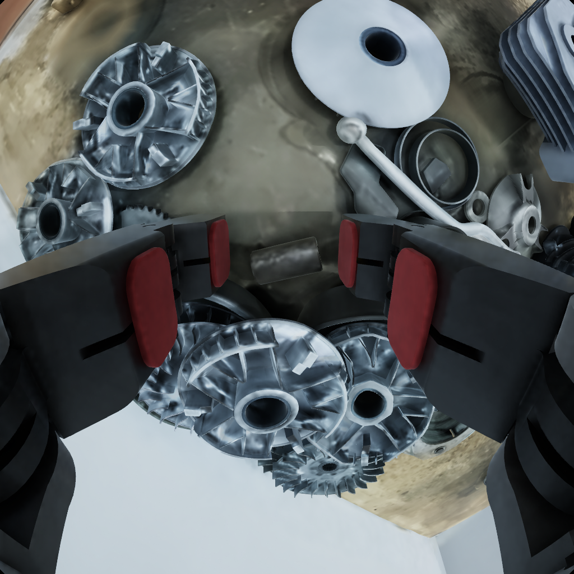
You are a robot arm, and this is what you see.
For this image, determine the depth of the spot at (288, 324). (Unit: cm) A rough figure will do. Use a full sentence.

Seen from the camera, the spot at (288, 324) lies at a depth of 15 centimetres.

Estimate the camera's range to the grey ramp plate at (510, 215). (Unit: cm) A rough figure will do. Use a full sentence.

Along the camera's viewing axis, the grey ramp plate at (510, 215) is 16 centimetres out.

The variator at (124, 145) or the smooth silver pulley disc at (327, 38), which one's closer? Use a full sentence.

The nearer to the camera, of the smooth silver pulley disc at (327, 38) and the variator at (124, 145), is the smooth silver pulley disc.

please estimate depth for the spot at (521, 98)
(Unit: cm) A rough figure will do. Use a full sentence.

The spot at (521, 98) lies at roughly 13 centimetres from the camera.

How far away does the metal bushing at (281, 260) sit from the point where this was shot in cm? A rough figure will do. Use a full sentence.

From the viewpoint of this photo, the metal bushing at (281, 260) is 18 centimetres away.

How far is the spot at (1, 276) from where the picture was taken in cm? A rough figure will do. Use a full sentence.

The z-distance from the camera to the spot at (1, 276) is 4 centimetres.

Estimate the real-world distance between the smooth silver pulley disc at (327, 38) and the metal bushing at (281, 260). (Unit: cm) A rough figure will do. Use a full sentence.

In the real scene, the smooth silver pulley disc at (327, 38) and the metal bushing at (281, 260) are separated by 15 centimetres, point to point.

